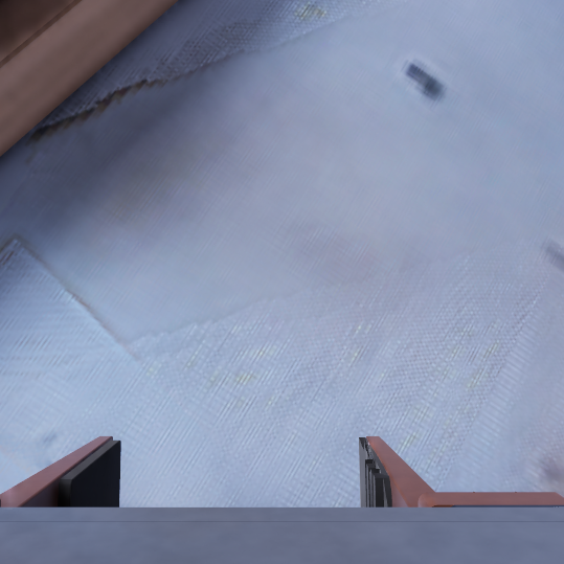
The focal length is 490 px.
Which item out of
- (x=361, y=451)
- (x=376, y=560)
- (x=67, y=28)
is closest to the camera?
(x=376, y=560)

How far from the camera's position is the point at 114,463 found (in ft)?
0.484

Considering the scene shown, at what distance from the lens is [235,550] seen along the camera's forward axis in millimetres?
66

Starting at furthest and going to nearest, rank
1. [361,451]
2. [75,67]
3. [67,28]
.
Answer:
[75,67] → [67,28] → [361,451]

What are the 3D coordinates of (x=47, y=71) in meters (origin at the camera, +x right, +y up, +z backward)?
(-0.088, 0.079, -0.182)

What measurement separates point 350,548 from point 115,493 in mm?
105

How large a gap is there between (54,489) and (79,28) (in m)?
0.155

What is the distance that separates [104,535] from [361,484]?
9.5cm

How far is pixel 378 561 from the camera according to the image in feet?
0.207

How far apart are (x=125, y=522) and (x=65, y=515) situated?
0.034ft

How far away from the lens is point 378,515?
7.7 cm

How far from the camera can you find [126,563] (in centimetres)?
6.3

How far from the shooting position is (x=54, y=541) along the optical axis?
69 millimetres

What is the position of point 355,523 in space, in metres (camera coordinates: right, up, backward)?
(0.011, -0.035, -0.074)

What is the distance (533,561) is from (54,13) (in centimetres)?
19.5

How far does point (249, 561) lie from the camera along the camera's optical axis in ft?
0.207

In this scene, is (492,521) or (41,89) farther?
(41,89)

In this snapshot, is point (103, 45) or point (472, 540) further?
point (103, 45)

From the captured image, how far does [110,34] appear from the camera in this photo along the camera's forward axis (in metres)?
0.195

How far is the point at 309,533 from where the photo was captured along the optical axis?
2.79 inches

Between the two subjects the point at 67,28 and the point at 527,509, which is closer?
the point at 527,509

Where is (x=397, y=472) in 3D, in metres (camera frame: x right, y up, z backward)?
(0.028, -0.046, -0.121)

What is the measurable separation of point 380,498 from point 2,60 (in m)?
0.175
